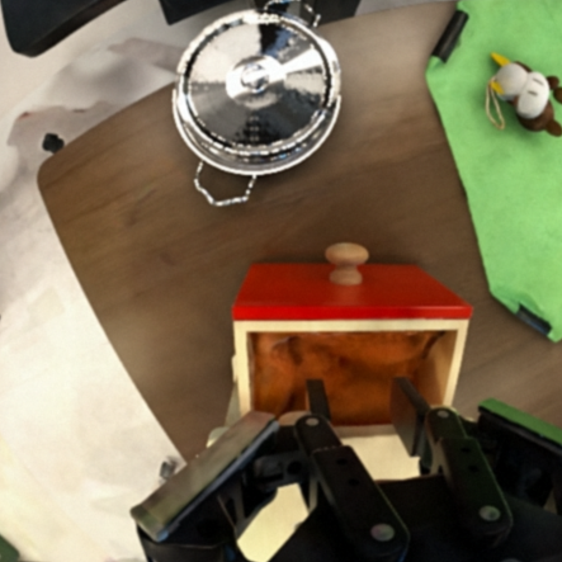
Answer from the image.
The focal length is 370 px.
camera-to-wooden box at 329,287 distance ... 19 cm.
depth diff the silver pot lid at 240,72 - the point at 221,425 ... -11 cm.
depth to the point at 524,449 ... 9 cm.
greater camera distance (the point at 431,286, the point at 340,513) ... The point at 431,286.
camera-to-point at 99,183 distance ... 24 cm.
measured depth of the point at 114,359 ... 108 cm.
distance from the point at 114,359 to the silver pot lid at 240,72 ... 109 cm.
